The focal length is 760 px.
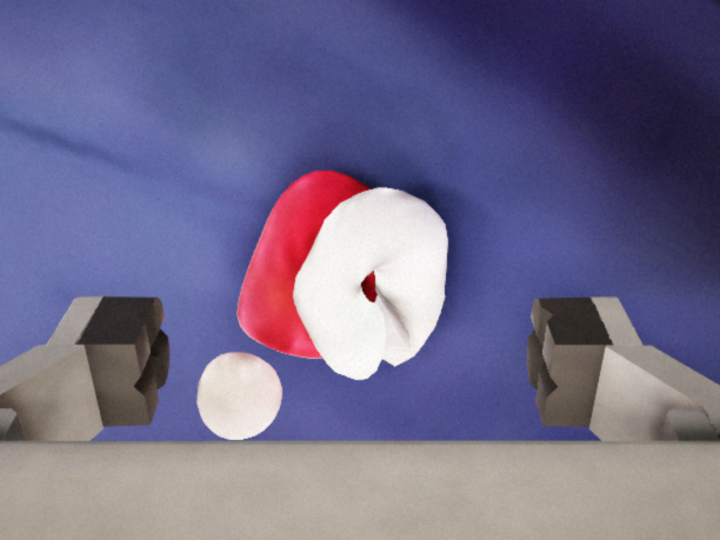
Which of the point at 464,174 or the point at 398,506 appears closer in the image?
the point at 398,506

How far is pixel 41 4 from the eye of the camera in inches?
5.70

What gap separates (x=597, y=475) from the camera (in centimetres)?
8.7

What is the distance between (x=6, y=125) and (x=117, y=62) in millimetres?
28

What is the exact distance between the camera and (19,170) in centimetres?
16.3

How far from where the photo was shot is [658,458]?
90 millimetres

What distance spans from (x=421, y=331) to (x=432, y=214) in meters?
0.03

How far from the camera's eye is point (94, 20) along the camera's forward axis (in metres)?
0.15

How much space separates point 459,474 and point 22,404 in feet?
0.23

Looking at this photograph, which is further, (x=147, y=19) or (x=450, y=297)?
(x=450, y=297)

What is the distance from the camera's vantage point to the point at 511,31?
0.477 ft

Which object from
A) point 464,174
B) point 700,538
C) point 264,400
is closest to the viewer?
point 700,538

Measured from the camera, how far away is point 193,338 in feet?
0.60

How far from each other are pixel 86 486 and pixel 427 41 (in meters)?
0.10

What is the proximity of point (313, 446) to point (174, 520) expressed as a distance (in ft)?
0.06

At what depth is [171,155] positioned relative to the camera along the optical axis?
0.16m

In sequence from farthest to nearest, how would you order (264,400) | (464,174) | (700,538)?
(464,174), (264,400), (700,538)

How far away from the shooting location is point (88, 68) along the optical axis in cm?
15.1

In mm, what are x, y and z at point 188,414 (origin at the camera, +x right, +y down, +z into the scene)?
(-44, 37, 197)

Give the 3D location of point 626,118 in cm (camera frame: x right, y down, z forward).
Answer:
(5.4, -3.1, 15.4)

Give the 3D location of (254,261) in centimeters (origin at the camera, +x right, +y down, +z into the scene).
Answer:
(-2.3, -0.2, 16.6)

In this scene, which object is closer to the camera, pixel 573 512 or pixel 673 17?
pixel 573 512

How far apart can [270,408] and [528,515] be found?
0.07 meters
